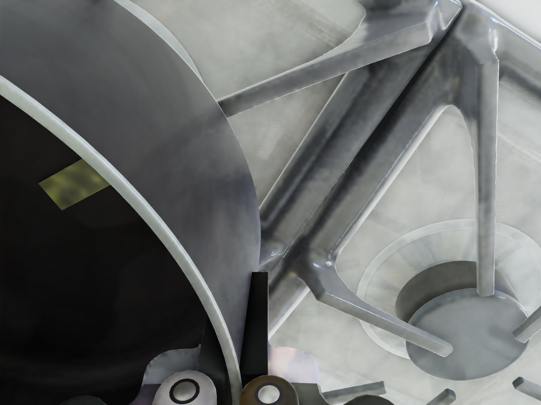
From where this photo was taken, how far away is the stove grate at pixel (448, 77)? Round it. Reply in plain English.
The camera sees the stove grate at pixel (448, 77) at a depth of 18 cm.

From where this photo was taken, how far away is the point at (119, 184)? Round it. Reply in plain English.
The camera sees the point at (119, 184) at a depth of 8 cm.

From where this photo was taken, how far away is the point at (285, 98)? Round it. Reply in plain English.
The camera sees the point at (285, 98) at a depth of 22 cm.

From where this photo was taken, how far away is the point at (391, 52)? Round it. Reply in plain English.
The camera sees the point at (391, 52) at a depth of 16 cm.

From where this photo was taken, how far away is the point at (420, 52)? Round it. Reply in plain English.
The camera sees the point at (420, 52) at a depth of 17 cm.

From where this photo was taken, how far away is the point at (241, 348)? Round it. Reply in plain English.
The camera sees the point at (241, 348) at a depth of 11 cm.

